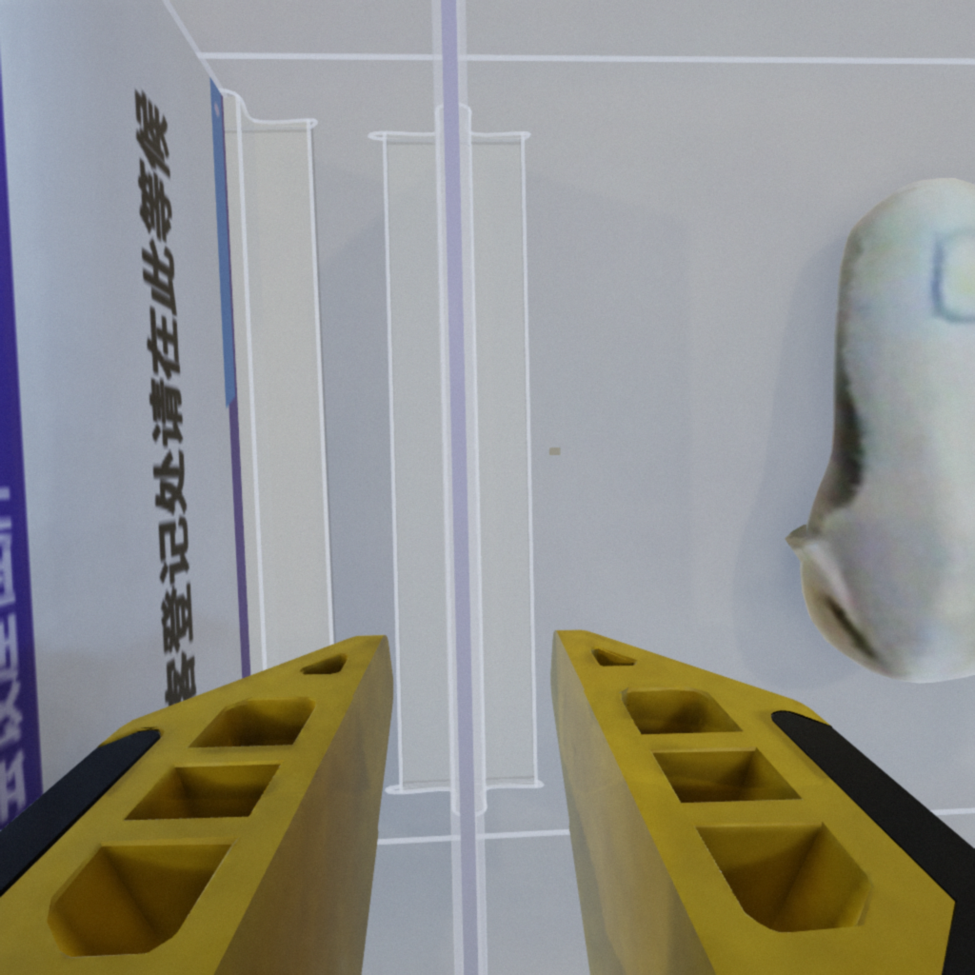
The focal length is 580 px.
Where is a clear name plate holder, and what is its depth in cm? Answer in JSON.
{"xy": [491, 742], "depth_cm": 18.0}
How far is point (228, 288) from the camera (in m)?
0.16
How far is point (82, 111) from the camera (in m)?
0.10
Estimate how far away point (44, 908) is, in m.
0.04
